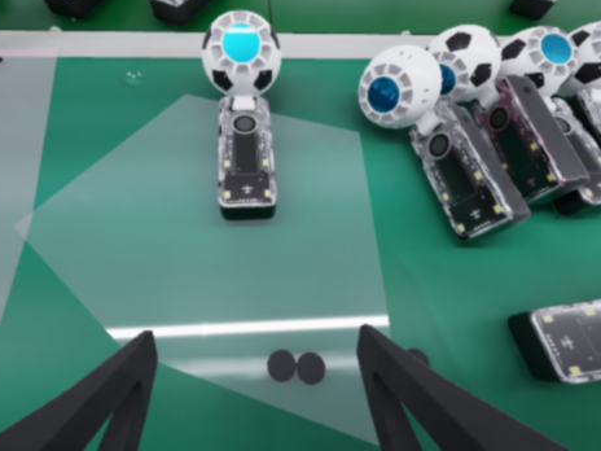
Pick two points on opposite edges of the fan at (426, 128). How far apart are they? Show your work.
True size ≈ 16.1 cm
Endpoints: (379, 54), (494, 235)
Size in pixels = √((494 - 379)² + (235 - 54)²) = 214 px
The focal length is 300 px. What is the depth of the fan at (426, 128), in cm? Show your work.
Distance from the camera = focal length × true size / size in pixels = 300 × 16.1 / 214 = 22.6 cm
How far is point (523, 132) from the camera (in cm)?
23.9
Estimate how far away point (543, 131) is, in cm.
23.1
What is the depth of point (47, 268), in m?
0.213
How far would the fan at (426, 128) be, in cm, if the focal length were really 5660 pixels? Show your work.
Distance from the camera = focal length × true size / size in pixels = 5660 × 16.1 / 214 = 425.8 cm
